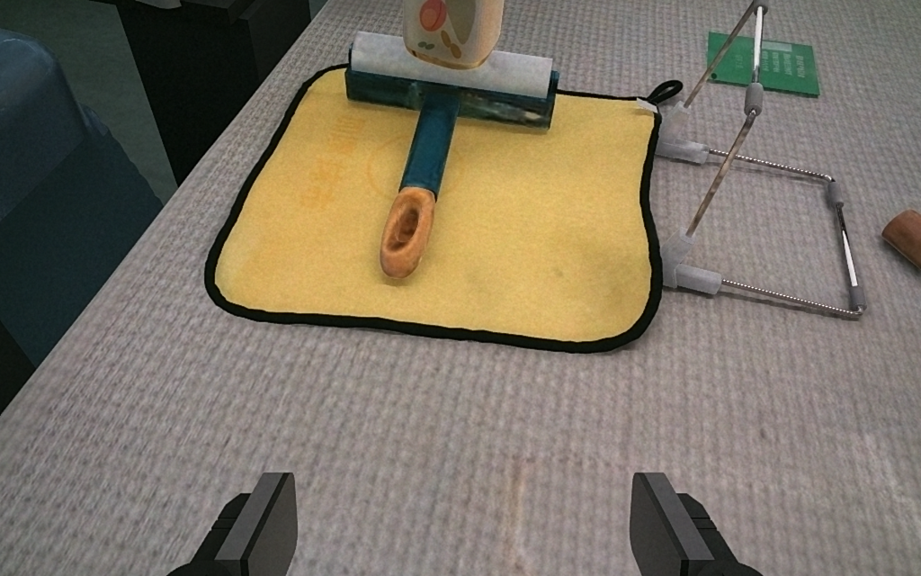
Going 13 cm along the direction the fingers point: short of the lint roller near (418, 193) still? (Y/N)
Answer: Y
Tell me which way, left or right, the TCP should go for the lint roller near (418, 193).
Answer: In the photo, the lint roller near (418, 193) is found to the left of the gripper.
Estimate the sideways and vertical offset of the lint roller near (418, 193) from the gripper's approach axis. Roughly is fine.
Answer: The alignment correction needed for the lint roller near (418, 193) in gripper coordinates is 3 cm to the left and 5 cm up.
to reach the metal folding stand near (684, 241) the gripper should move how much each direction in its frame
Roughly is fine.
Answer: The displacement from the fingertips to the metal folding stand near (684, 241) in the end-effector frame is 13 cm to the right, 2 cm up and 24 cm forward.
